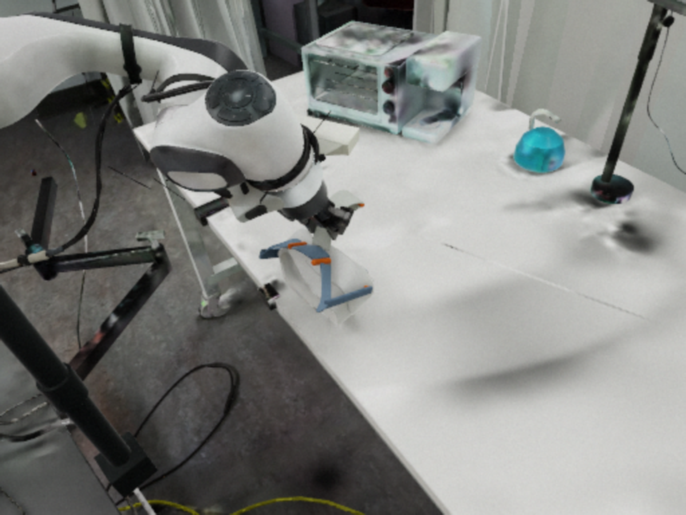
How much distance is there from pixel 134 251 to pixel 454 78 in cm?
87.3

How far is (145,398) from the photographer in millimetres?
1697

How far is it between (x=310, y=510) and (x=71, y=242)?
105.0 centimetres

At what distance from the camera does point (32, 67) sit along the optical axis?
0.509m

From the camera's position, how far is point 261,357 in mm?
1794

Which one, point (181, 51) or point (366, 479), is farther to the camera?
point (366, 479)

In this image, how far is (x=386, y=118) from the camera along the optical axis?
131.1cm

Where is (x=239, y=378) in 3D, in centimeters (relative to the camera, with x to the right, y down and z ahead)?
(-36.5, 42.6, 173.2)

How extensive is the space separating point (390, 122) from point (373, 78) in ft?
0.882

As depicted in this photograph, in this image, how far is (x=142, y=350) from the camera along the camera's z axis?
6.078 feet

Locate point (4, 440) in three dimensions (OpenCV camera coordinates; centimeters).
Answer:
(-51.9, 28.1, 75.6)

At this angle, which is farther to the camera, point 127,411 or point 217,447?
point 127,411

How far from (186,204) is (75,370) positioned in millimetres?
1047

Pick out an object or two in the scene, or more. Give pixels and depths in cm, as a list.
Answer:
- toaster oven (391, 85): 122.6 cm
- blue kettle (533, 150): 115.1 cm
- white headgear (339, 283): 76.4 cm

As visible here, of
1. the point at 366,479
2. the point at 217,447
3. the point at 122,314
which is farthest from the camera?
the point at 217,447

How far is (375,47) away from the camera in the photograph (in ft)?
4.247

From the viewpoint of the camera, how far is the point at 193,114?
521mm

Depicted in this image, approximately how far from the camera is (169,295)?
2.057 meters
